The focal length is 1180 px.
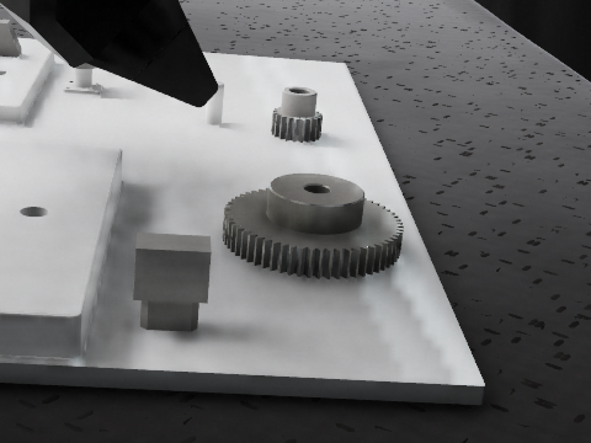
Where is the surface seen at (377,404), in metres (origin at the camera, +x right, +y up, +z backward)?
(0.023, -0.051, -0.325)

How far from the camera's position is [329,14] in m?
0.854

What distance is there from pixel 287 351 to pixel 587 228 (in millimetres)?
185

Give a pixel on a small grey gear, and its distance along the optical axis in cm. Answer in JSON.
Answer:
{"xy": [293, 112], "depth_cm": 52.5}

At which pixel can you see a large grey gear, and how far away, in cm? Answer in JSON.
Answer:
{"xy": [293, 204], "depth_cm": 39.4}

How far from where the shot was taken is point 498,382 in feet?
1.129

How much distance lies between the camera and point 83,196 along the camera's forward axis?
0.398 meters

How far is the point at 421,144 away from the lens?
567 millimetres

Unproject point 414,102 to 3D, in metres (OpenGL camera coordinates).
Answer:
(0.065, 0.065, -0.639)

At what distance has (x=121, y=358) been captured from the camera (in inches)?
12.68

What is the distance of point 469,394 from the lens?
12.86 inches

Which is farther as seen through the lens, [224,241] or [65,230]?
[224,241]

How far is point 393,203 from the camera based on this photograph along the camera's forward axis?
462 millimetres

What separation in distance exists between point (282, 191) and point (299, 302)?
49mm

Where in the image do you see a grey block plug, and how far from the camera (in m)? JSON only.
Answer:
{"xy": [160, 267], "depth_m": 0.331}

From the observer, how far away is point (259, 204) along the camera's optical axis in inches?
16.42

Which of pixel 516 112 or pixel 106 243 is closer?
pixel 106 243

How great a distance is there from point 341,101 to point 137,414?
319mm

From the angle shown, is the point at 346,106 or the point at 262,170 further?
the point at 346,106

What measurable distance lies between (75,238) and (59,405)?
0.226ft
